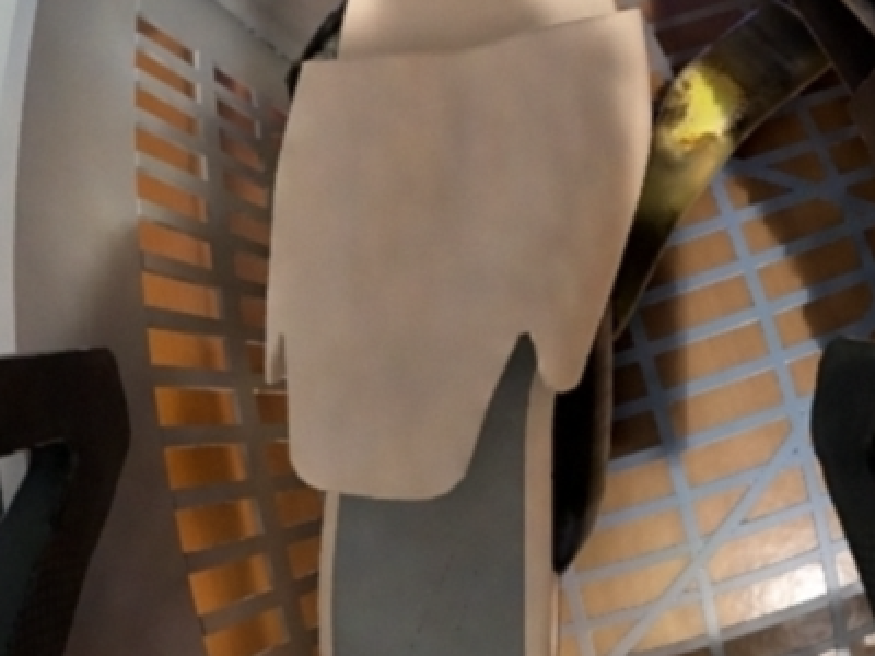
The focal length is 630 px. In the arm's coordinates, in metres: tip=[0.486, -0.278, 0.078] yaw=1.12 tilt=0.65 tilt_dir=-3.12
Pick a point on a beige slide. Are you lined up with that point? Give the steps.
Beige slide: pixel (397, 340)
Going straight down, the gripper lands at: (551, 406)
Error right in the image ≈ -0.023 m
Error up in the image ≈ 0.011 m
Image right, in the arm's axes = (cos(yaw), sin(yaw)) = (cos(1.12), sin(1.12)) = (0.436, 0.900)
Image up, in the arm's axes = (-sin(yaw), cos(yaw)) = (-0.900, 0.436)
Move = error right · image right + error up · image up = -0.023 · (0.436, 0.900) + 0.011 · (-0.900, 0.436) = (-0.020, -0.016) m
New position = tip + move = (0.486, -0.278) + (-0.020, -0.016) = (0.466, -0.294) m
Distance to move = √((-0.020)² + (-0.016)²) = 0.026 m
Lined up (within 0.02 m)? 0.026 ≥ 0.02, so no
